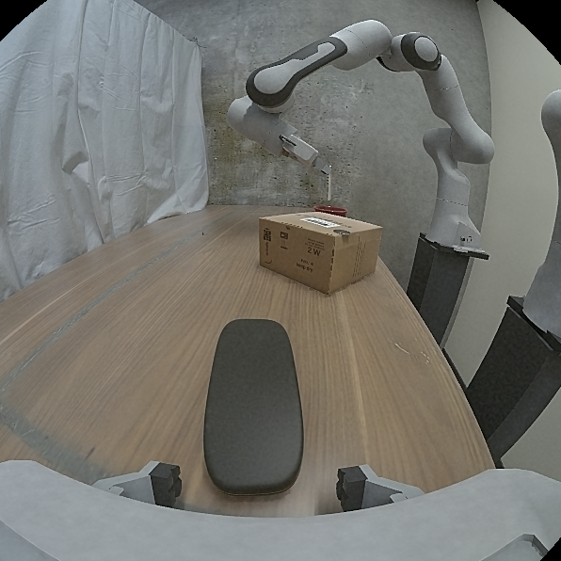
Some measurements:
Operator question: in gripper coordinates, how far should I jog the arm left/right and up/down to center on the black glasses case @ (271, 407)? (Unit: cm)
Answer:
0.7 centimeters to the right and 3.0 centimeters up
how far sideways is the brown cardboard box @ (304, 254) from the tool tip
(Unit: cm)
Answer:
5.5 centimeters to the right
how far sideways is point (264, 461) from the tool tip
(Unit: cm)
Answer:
0.3 centimeters to the right
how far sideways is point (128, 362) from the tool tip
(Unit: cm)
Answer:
13.3 centimeters to the left
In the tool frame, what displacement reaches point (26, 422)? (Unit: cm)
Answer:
20.6 centimeters to the left, 1.2 centimeters down and 3.2 centimeters forward
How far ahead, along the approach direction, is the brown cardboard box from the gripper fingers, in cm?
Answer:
23.4 centimeters
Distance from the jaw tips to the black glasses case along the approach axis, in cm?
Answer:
4.1 centimeters
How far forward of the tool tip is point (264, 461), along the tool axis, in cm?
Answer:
1.5 centimeters
